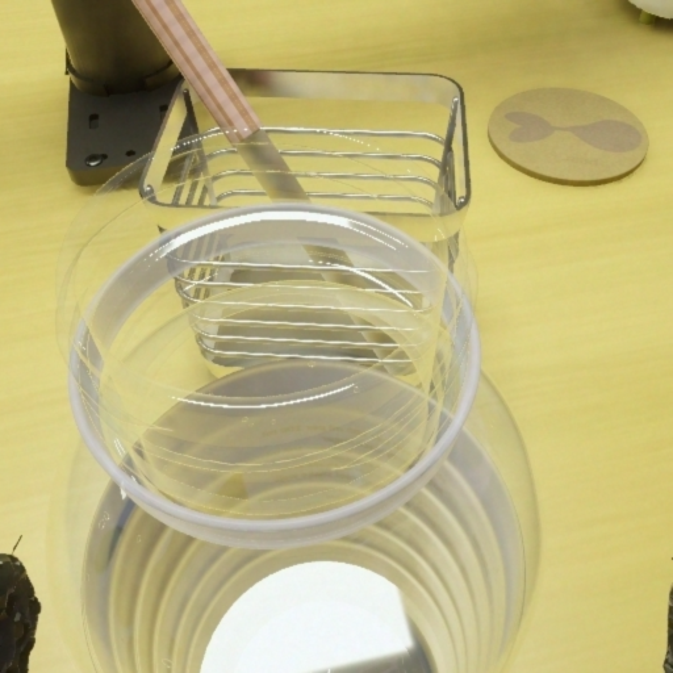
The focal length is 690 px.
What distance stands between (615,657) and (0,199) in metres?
0.36

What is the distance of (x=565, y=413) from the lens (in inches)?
11.19

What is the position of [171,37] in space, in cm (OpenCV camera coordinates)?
(-5.8, -10.5, 24.3)

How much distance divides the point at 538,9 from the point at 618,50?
72 millimetres

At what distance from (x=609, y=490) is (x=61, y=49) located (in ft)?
1.45

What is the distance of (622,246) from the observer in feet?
1.13

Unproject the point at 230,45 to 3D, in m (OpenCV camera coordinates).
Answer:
(-0.073, -0.200, 0.473)

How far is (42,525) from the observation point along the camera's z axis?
0.26 metres

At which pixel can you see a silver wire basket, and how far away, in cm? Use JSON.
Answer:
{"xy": [345, 84], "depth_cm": 26.2}

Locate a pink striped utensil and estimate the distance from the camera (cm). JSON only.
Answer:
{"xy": [191, 46], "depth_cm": 24.4}

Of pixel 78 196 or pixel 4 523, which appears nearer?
pixel 4 523

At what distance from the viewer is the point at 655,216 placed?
358mm

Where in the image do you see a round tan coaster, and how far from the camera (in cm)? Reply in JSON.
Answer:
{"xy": [611, 147], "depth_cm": 38.7}

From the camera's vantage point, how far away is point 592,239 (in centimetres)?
34.8

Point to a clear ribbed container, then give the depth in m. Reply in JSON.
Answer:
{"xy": [238, 505], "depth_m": 0.060}

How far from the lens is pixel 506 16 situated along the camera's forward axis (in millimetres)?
492

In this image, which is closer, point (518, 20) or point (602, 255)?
point (602, 255)

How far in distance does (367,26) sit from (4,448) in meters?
0.37

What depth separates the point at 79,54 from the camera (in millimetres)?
396

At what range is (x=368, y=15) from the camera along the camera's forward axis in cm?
49.7

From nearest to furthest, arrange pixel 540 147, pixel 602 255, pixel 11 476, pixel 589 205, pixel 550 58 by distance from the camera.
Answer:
pixel 11 476 < pixel 602 255 < pixel 589 205 < pixel 540 147 < pixel 550 58
